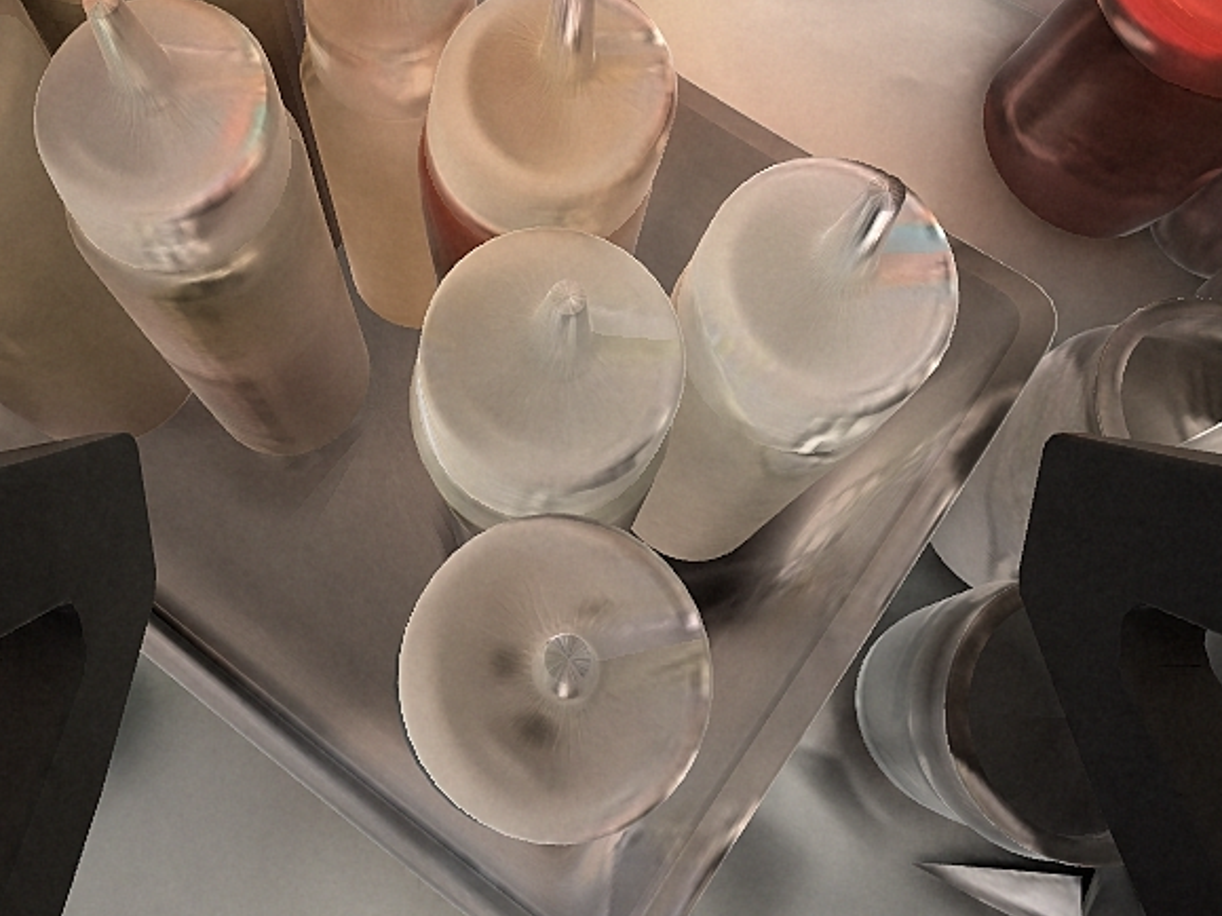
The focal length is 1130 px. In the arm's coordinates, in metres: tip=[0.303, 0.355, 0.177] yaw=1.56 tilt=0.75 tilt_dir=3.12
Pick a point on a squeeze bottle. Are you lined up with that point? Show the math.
Squeeze bottle: at (562, 729)
Going straight down, the gripper lands at: (549, 628)
Error right in the image ≈ 0.002 m
Error up in the image ≈ -0.014 m
Image right, in the arm's axes = (cos(yaw), sin(yaw)) = (cos(1.56), sin(1.56)) = (0.011, 1.000)
Image up, in the arm's axes = (-sin(yaw), cos(yaw)) = (-1.000, 0.011)
Move = error right · image right + error up · image up = 0.002 · (0.011, 1.000) + (-0.014) · (-1.000, 0.011) = (0.014, 0.002) m
Target = tip + move = (0.303, 0.355) + (0.014, 0.002) = (0.317, 0.357) m
Distance to move = √(0.014² + 0.002²) = 0.014 m
Lined up (within 0.02 m)? 0.014 < 0.02, so yes
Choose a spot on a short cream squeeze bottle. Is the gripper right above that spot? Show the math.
Short cream squeeze bottle: at (518, 326)
Going straight down, the gripper lands at: (549, 628)
Error right in the image ≈ -0.005 m
Error up in the image ≈ 0.049 m
Image right, in the arm's axes = (cos(yaw), sin(yaw)) = (cos(1.56), sin(1.56)) = (0.011, 1.000)
Image up, in the arm's axes = (-sin(yaw), cos(yaw)) = (-1.000, 0.011)
Move = error right · image right + error up · image up = -0.005 · (0.011, 1.000) + 0.049 · (-1.000, 0.011) = (-0.049, -0.004) m
Target = tip + move = (0.303, 0.355) + (-0.049, -0.004) = (0.254, 0.351) m
Distance to move = √((-0.049)² + (-0.004)²) = 0.049 m
Lined up (within 0.02 m)? 0.049 ≥ 0.02, so no
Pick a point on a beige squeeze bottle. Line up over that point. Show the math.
Beige squeeze bottle: at (182, 110)
Going straight down, the gripper lands at: (549, 628)
Error right in the image ≈ -0.063 m
Error up in the image ≈ 0.088 m
Image right, in the arm's axes = (cos(yaw), sin(yaw)) = (cos(1.56), sin(1.56)) = (0.011, 1.000)
Image up, in the arm's axes = (-sin(yaw), cos(yaw)) = (-1.000, 0.011)
Move = error right · image right + error up · image up = -0.063 · (0.011, 1.000) + 0.088 · (-1.000, 0.011) = (-0.089, -0.062) m
Target = tip + move = (0.303, 0.355) + (-0.089, -0.062) = (0.214, 0.293) m
Distance to move = √((-0.089)² + (-0.062)²) = 0.108 m
Lined up already (within 0.02 m)? 0.108 ≥ 0.02, so no
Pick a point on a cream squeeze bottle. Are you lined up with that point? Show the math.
Cream squeeze bottle: at (847, 328)
Going straight down, the gripper lands at: (549, 628)
Error right in the image ≈ 0.050 m
Error up in the image ≈ 0.050 m
Image right, in the arm's axes = (cos(yaw), sin(yaw)) = (cos(1.56), sin(1.56)) = (0.011, 1.000)
Image up, in the arm's axes = (-sin(yaw), cos(yaw)) = (-1.000, 0.011)
Move = error right · image right + error up · image up = 0.050 · (0.011, 1.000) + 0.050 · (-1.000, 0.011) = (-0.049, 0.051) m
Target = tip + move = (0.303, 0.355) + (-0.049, 0.051) = (0.254, 0.406) m
Distance to move = √((-0.049)² + 0.051²) = 0.071 m
Lined up (within 0.02 m)? 0.071 ≥ 0.02, so no
